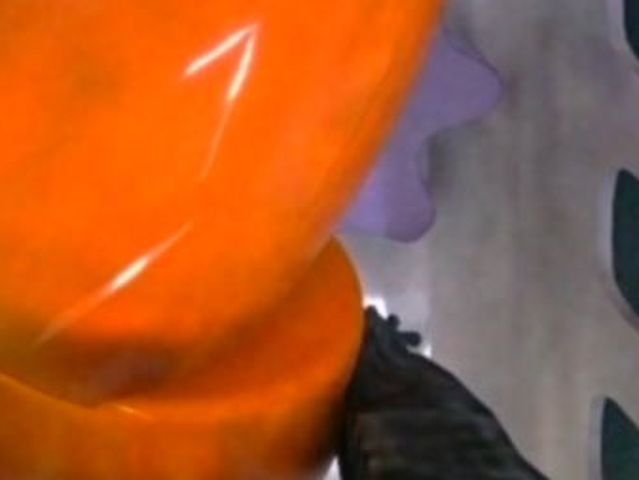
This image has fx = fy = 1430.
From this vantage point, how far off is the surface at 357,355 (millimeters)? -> 111 mm.
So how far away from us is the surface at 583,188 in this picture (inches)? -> 5.7 in.
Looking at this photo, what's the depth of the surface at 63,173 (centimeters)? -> 8.7 cm.
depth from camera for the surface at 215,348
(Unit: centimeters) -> 9.8 cm.
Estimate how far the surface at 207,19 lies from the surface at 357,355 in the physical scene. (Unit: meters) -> 0.034 m.
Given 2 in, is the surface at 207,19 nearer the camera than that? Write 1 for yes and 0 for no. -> 0
